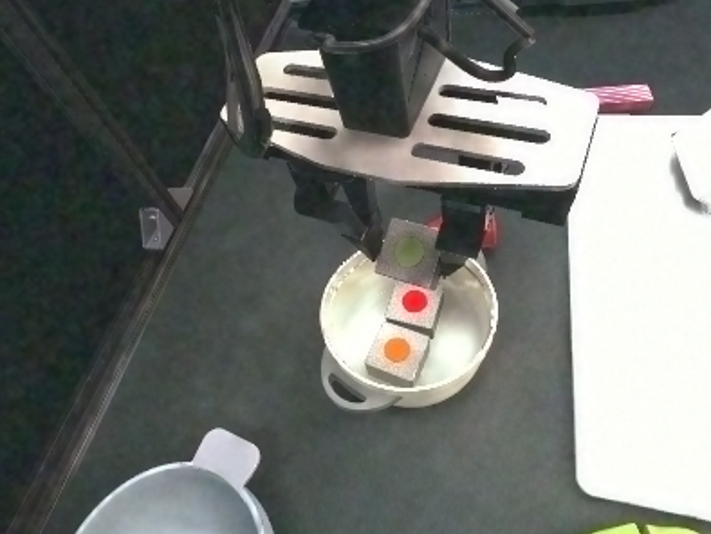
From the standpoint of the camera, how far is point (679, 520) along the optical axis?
238 mm

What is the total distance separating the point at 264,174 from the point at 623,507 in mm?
420

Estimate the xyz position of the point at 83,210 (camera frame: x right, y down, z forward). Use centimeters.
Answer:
(-21.6, -4.4, 34.3)

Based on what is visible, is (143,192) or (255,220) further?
(255,220)

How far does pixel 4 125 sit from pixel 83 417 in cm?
20.9

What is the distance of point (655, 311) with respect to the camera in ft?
1.000

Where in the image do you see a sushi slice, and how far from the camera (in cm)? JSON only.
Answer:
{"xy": [403, 260], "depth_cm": 25.9}

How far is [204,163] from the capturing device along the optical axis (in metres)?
0.479

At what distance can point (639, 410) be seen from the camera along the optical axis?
0.269m

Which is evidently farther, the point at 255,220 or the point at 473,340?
the point at 255,220

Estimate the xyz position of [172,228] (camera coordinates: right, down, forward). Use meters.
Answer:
(-0.176, -0.036, 0.413)

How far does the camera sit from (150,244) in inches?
15.93

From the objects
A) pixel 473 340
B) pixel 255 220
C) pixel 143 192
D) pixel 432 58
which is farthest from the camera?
pixel 255 220

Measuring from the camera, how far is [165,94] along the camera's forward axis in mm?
431

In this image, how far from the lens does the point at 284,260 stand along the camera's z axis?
397 millimetres

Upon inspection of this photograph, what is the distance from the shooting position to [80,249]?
1.120ft

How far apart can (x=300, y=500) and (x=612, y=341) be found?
240 mm

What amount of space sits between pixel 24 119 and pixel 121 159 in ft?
0.214
